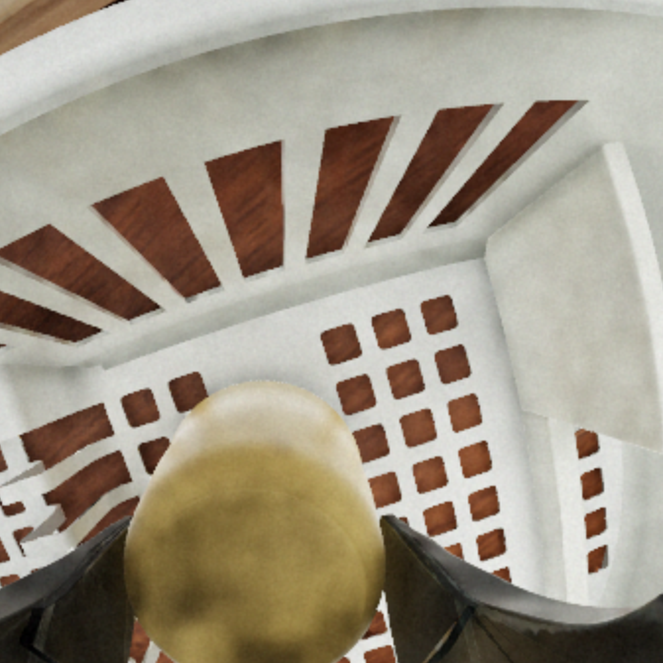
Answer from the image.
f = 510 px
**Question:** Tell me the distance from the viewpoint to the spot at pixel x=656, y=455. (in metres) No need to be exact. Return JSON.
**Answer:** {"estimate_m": 0.21}

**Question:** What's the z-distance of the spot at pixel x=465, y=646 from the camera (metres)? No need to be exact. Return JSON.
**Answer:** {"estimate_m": 0.08}

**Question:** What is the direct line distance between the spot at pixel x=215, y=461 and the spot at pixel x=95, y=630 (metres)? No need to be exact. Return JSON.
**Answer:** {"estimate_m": 0.05}

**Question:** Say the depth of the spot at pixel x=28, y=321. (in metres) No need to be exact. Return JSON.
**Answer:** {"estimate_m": 0.20}

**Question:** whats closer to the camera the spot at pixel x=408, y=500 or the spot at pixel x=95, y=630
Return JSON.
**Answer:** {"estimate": "spot at pixel x=95, y=630"}

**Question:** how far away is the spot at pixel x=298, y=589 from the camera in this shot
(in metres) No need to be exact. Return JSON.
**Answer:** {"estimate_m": 0.10}

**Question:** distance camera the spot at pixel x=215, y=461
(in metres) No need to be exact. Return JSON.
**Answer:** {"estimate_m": 0.11}

